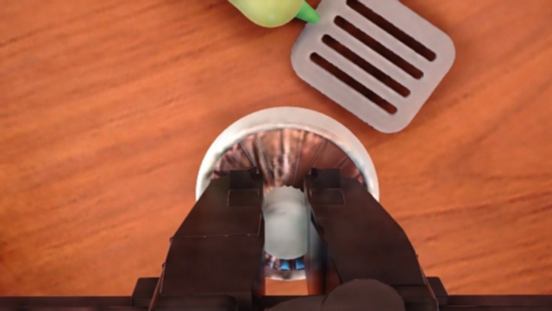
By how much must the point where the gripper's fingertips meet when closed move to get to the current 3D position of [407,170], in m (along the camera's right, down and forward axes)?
(0.039, -0.010, 0.042)

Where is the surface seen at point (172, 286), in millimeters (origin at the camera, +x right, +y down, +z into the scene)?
(-16, 20, 86)

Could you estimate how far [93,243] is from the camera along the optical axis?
18.5 cm

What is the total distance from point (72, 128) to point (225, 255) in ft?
0.32

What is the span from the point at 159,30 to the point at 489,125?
10.3 cm

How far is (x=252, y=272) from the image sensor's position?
8.9 centimetres

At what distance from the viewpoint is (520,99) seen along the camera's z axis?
0.549ft

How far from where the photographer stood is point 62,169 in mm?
177

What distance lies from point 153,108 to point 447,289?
0.374 ft

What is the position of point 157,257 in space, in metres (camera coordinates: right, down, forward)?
(-0.040, 0.034, 0.186)

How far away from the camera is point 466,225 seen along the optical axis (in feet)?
0.59

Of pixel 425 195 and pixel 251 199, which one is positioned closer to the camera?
pixel 251 199

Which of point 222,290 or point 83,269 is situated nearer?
point 222,290

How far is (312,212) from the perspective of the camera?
0.11 m

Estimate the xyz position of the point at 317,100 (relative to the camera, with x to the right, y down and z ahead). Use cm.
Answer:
(1.3, -1.6, 16.8)

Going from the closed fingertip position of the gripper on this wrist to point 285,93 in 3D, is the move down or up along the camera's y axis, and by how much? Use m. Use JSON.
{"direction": "up", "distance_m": 0.033}

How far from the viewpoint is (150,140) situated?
173mm

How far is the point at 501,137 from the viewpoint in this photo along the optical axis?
17.1 cm

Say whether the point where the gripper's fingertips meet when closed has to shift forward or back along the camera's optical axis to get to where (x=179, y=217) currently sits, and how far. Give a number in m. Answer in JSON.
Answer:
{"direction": "forward", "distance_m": 0.048}

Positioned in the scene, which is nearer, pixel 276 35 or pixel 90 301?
pixel 90 301

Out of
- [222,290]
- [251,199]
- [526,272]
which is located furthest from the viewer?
[526,272]

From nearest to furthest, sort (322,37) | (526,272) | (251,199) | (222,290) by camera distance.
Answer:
(222,290) < (251,199) < (322,37) < (526,272)

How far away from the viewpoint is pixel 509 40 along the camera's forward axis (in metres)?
0.16

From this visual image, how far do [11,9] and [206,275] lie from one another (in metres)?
0.12

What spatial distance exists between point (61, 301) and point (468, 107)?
0.13m

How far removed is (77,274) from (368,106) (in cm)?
11.2

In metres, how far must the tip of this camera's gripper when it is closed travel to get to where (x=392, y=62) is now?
0.06
